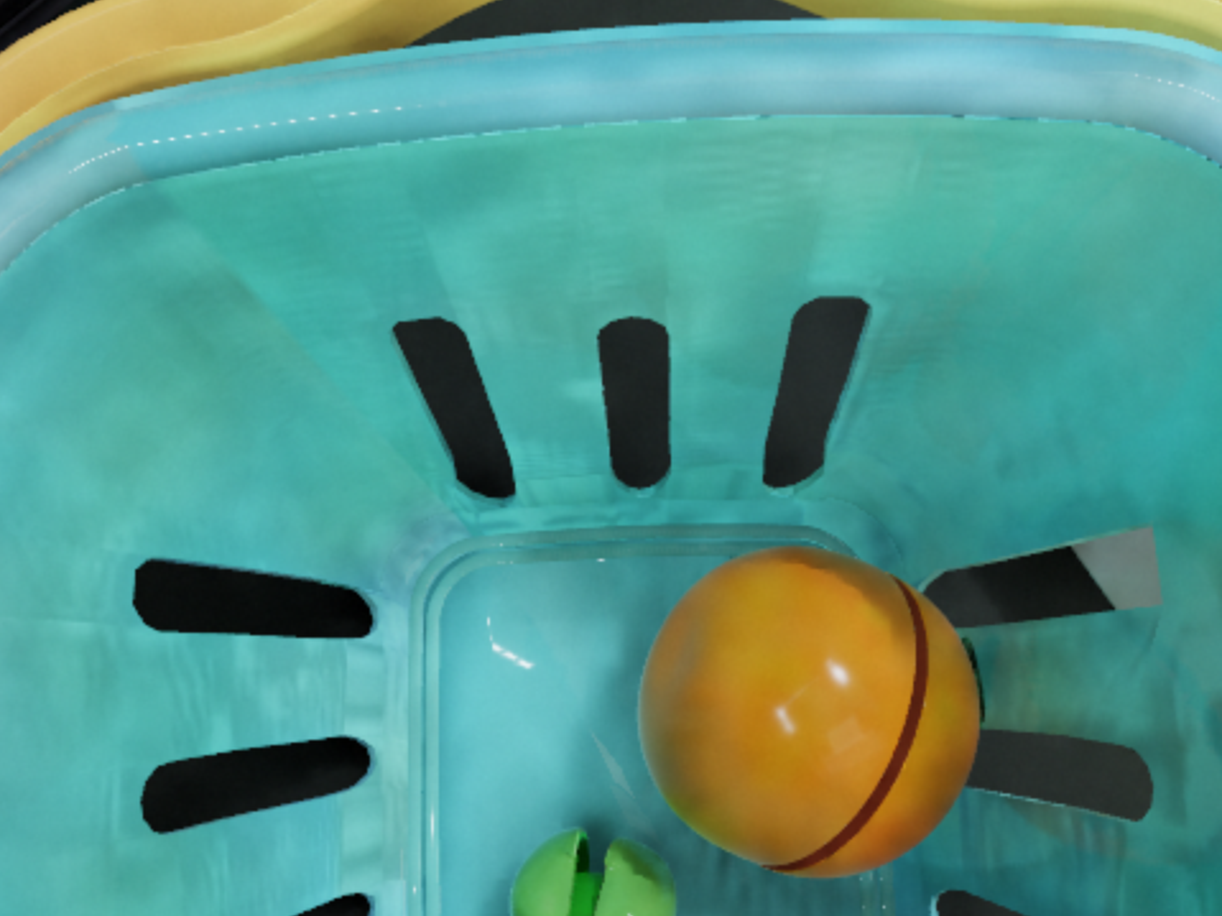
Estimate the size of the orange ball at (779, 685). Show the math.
True size ≈ 5.5 cm
Edge pixels: (704, 836), (845, 553)
Apparent size = √((845 − 704)² + (836 − 553)²) = 316 px
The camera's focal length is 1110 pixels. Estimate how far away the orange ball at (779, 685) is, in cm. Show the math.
Distance = focal length × true size ÷ apparent size = 1110 × 5.5 ÷ 316 = 19.3 cm
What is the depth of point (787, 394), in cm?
24.5
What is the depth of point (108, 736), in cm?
16.0
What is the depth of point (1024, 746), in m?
0.234
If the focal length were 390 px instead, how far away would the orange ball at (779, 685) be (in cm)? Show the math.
Distance = focal length × true size ÷ apparent size = 390 × 5.5 ÷ 316 = 6.8 cm
